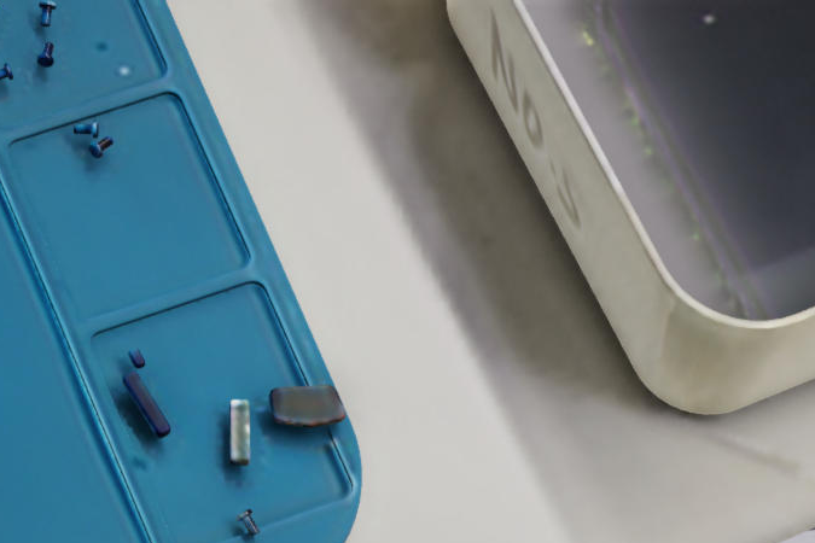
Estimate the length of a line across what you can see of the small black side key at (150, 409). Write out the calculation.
Physical span ≈ 1.1 cm
Opposite edges: (127, 372), (166, 435)
Span in pixels = √((166 - 127)² + (435 - 372)²) = 74 px
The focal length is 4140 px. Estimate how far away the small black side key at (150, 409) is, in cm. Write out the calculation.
Distance from the camera = focal length · physical span / span in pixels = 4140 · 1.1 / 74 = 61.5 cm
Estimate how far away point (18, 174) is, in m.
0.59
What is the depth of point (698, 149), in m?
0.60
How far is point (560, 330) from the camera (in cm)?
59.3
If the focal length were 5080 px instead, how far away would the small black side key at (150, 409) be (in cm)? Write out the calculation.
Distance from the camera = focal length · physical span / span in pixels = 5080 · 1.1 / 74 = 75.5 cm
